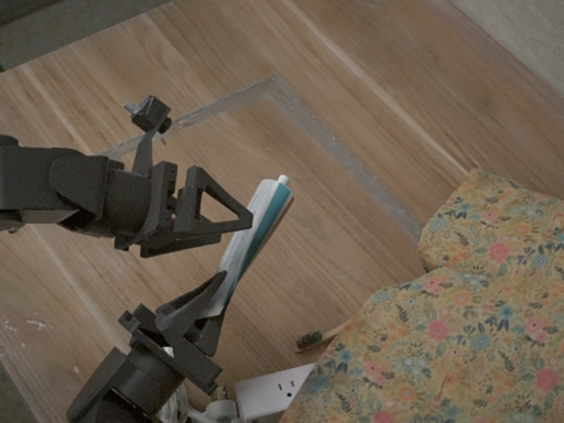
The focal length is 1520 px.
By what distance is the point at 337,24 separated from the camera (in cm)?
196.7

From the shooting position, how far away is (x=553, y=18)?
5.821 ft

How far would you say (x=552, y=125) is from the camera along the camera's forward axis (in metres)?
1.81

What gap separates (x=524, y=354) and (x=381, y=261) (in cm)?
24.5

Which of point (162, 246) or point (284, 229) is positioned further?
point (284, 229)

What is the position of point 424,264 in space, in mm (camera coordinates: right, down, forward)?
(150, 56, 1597)

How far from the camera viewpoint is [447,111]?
183.8cm

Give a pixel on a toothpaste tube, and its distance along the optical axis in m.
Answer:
(238, 261), 1.433 m

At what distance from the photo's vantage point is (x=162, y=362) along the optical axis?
1403 millimetres

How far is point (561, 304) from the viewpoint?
150.8 cm

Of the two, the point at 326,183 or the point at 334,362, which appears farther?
the point at 326,183

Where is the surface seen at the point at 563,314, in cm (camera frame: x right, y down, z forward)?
(27.7, 10.1, 150.0)

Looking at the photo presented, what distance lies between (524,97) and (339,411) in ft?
1.80

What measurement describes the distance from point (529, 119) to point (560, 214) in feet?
0.81

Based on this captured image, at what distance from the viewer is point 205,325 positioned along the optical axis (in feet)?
4.66

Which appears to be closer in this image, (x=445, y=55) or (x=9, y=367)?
(x=9, y=367)

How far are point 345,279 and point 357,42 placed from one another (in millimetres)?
400

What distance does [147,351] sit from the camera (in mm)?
1408
